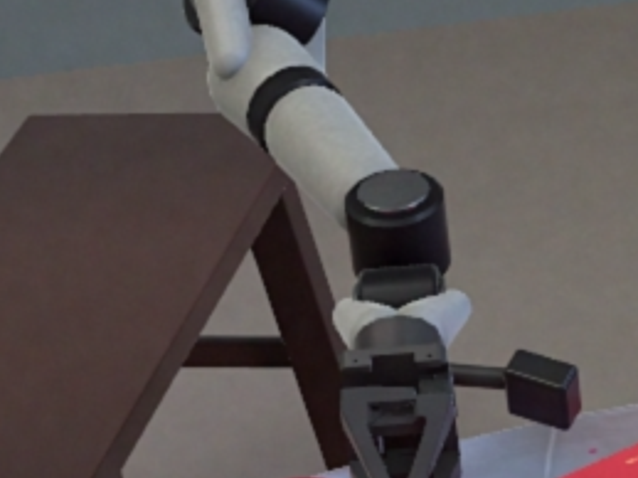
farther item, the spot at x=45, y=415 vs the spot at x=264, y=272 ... the spot at x=264, y=272
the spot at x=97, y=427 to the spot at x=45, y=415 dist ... 0.06 metres
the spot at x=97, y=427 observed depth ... 3.42 metres
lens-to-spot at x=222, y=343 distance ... 4.13 metres
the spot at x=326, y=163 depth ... 2.64 metres
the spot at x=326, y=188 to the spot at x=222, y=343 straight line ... 1.50 metres
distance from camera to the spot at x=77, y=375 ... 3.52 metres
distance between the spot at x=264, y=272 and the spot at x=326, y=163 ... 1.38 metres
